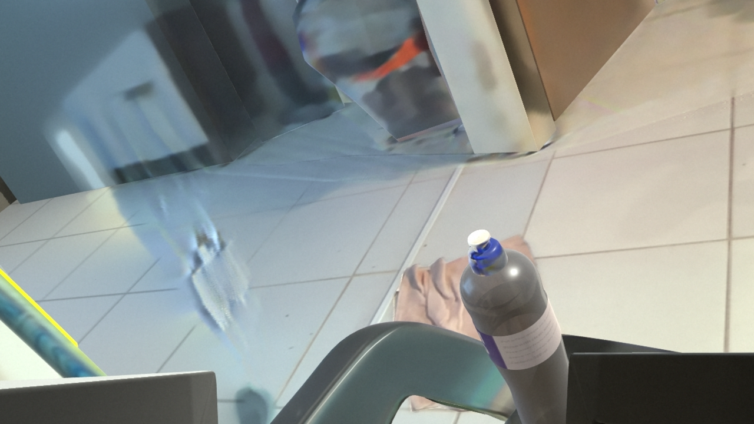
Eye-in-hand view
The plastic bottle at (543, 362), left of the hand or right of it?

Right

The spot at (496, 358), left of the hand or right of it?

Right

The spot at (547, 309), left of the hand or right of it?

Right

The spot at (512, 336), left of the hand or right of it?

Right

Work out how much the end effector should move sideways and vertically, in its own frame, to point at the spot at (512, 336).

Right: 9.2 cm, down: 12.6 cm

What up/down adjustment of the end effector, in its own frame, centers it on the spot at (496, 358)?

Down: 15.1 cm

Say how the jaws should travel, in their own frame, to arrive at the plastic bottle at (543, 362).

Right: 11.7 cm, down: 15.0 cm, forward: 39.0 cm

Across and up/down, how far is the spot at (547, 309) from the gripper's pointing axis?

Right: 11.8 cm, down: 11.0 cm

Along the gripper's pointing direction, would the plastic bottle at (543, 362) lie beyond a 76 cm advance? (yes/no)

No

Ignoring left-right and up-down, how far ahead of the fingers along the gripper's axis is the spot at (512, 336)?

37.8 cm

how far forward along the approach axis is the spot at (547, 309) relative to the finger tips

38.9 cm

